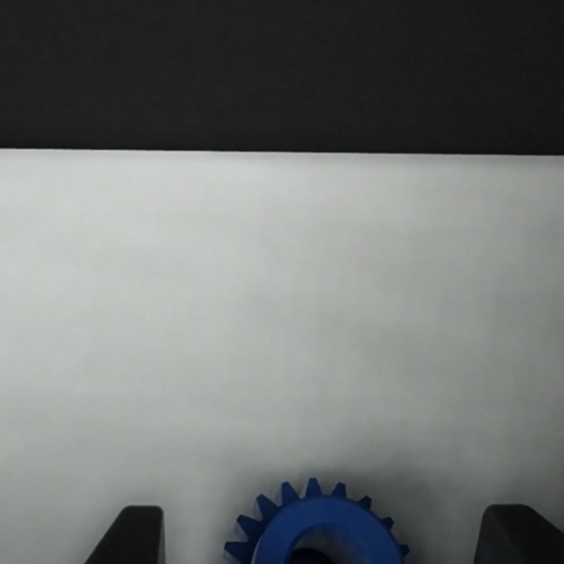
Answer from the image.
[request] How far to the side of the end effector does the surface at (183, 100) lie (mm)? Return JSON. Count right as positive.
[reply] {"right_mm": -16}
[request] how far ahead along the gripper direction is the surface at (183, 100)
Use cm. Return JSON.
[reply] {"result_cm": 7.6}
